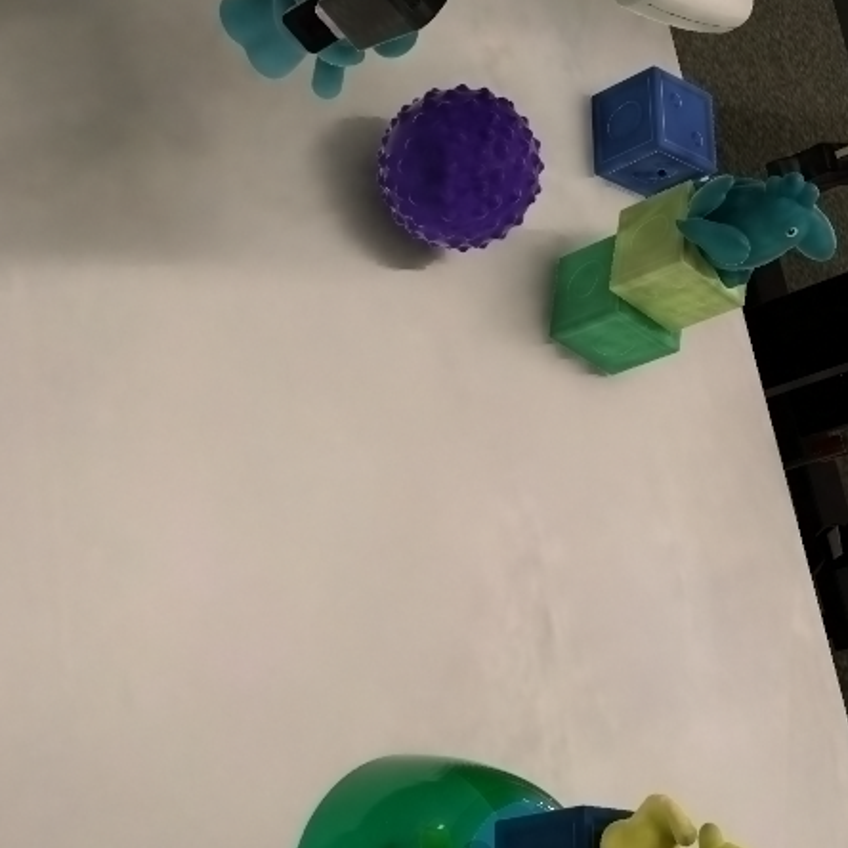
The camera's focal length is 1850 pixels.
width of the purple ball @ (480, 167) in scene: 0.084 metres
